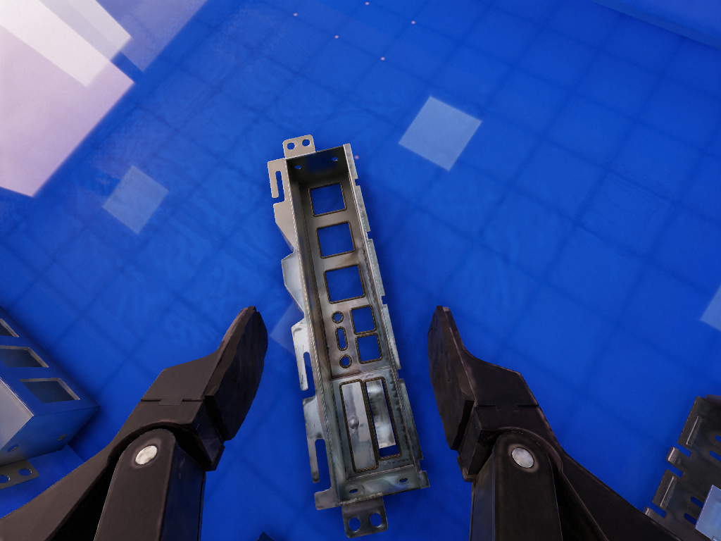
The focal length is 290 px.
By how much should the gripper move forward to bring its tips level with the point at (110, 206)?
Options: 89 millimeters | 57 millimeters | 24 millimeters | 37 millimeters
57 millimeters

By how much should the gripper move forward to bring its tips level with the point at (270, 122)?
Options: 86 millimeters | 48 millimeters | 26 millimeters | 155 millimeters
86 millimeters

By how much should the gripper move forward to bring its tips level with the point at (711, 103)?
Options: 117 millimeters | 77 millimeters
77 millimeters

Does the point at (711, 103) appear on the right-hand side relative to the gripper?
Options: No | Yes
Yes

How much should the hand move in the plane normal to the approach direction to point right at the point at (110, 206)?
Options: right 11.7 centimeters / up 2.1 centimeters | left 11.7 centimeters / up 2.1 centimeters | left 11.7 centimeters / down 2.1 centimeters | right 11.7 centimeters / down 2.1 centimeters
left 11.7 centimeters / up 2.1 centimeters

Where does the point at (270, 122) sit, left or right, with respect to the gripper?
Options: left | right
left

